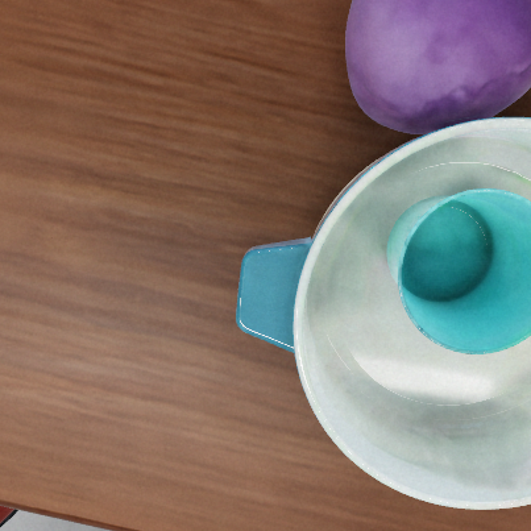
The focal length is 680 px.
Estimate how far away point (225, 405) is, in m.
0.284
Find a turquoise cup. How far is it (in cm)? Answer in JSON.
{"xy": [478, 266], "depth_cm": 26.0}
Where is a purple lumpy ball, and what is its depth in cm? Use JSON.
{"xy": [477, 15], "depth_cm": 19.2}
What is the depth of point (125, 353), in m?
0.280
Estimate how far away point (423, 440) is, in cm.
26.6
